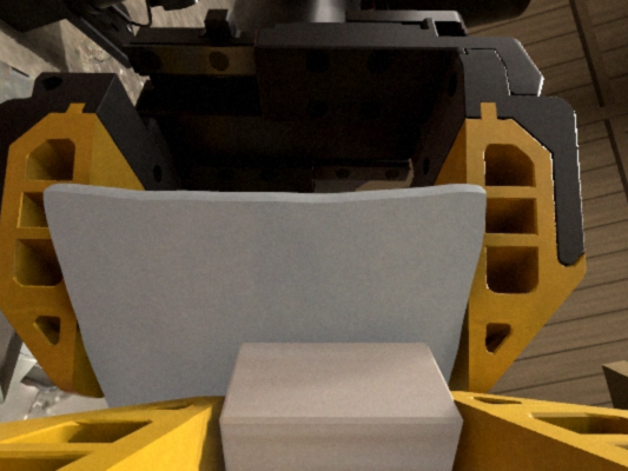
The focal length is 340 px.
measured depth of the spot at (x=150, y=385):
7.4 cm.
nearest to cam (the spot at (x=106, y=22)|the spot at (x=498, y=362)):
The spot at (x=498, y=362).
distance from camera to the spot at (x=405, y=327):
6.8 cm.
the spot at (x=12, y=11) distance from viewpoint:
36.0 cm.
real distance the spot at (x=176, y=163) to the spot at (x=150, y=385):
8.0 cm.
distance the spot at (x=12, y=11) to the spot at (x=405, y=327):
51.4 cm.
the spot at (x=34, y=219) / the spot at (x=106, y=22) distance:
44.1 cm.
